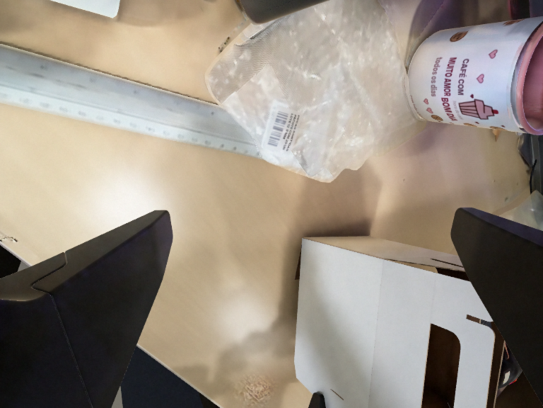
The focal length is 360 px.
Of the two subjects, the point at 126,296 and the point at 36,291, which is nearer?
the point at 36,291

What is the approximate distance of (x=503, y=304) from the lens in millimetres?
88

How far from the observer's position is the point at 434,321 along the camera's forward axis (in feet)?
0.67

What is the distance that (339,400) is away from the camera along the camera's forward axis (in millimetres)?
271

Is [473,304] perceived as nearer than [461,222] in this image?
No

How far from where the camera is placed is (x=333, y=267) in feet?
0.94

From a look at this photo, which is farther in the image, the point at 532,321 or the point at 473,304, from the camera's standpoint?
the point at 473,304

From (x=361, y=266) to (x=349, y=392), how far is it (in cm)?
9.2

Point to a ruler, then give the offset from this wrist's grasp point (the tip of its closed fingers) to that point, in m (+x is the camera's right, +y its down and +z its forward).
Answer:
[207,120], offset (-0.058, -0.066, 0.147)

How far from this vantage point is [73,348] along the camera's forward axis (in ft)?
0.22

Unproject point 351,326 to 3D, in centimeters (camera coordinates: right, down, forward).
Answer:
(5.9, 9.0, 26.3)

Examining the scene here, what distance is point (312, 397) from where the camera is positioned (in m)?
0.29

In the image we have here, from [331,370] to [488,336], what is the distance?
0.450ft

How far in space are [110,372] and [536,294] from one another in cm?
9.4

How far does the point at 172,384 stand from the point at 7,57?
583mm

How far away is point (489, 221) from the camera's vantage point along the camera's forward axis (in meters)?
0.09

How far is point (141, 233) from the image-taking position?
89 millimetres

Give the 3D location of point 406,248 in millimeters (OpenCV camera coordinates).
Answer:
(112, 37, 297)
